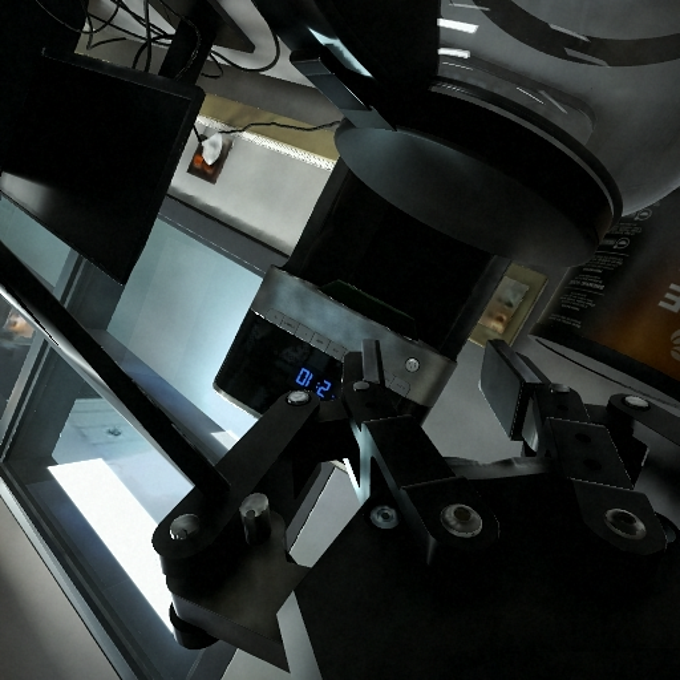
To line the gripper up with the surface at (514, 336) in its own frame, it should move 189 mm right and 146 mm down.
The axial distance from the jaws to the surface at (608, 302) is 212 mm.
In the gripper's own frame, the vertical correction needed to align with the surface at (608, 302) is 44 mm down.
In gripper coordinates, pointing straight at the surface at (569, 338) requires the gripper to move down.
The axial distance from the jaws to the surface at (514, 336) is 372 mm.
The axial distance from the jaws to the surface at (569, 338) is 212 mm.
